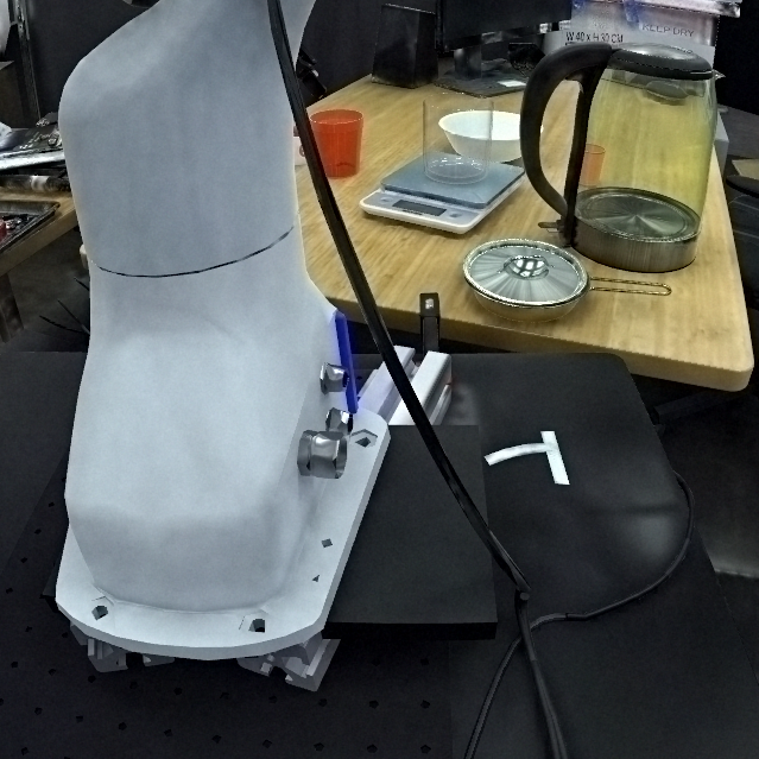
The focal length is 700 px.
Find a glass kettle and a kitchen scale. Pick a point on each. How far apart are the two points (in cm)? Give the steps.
Glass kettle: at (665, 175), depth ~ 67.7 cm
Kitchen scale: at (428, 200), depth ~ 83.9 cm
Difference across the image ~ 24.7 cm
Depth difference = 83.9 - 67.7 = 16.2 cm
Total distance = sqrt(difference across the image**2 + depth difference**2) = sqrt(24.7**2 + 16.2**2) = 29.5 cm
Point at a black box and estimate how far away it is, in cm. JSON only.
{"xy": [393, 52], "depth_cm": 138.9}
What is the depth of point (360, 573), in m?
0.326
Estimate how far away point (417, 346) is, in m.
1.920
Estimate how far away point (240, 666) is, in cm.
32.0
